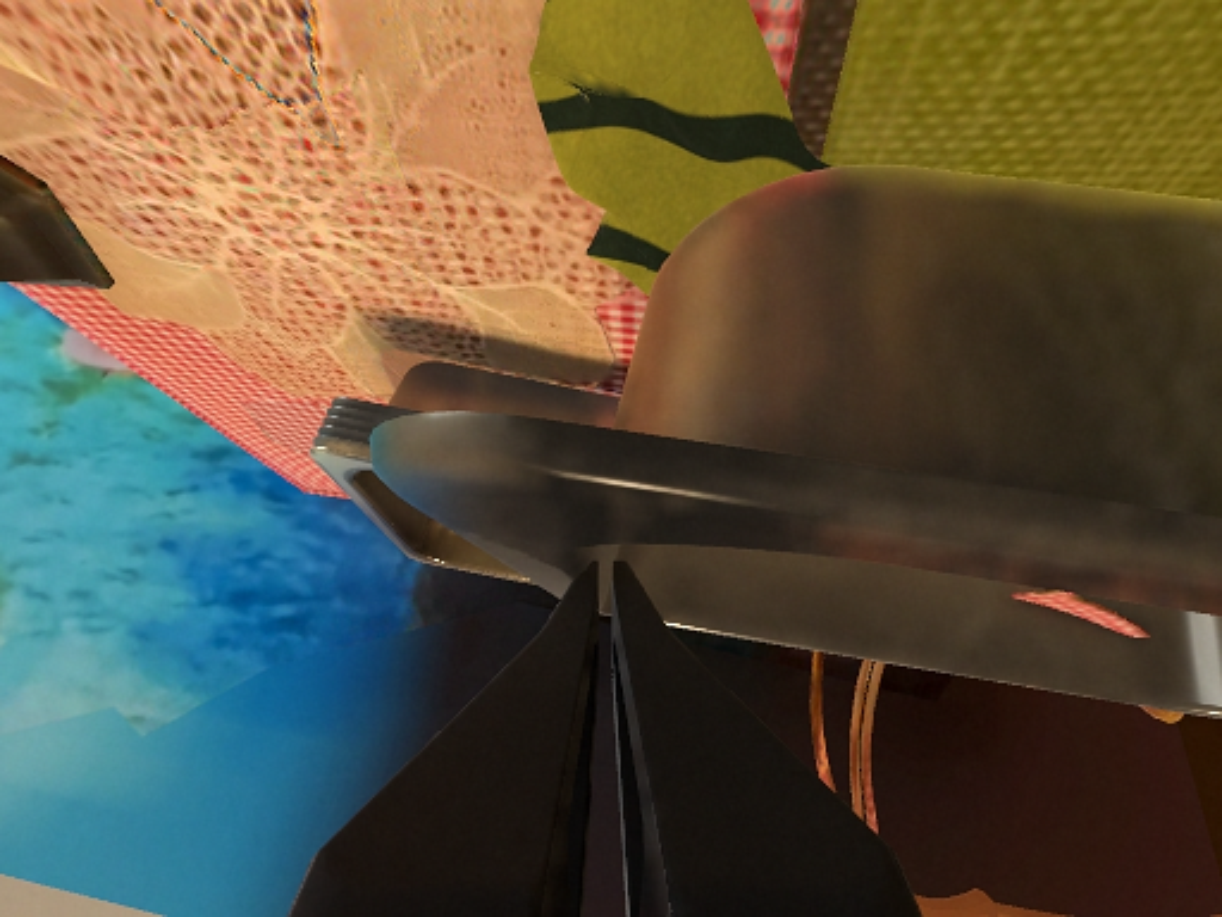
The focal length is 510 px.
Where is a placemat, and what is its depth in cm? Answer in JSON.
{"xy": [822, 68], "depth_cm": 17.0}
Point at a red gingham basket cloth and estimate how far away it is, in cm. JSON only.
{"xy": [1122, 626], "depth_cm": 25.5}
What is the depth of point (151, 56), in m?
0.207
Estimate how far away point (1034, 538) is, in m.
0.031
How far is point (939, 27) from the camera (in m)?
0.155
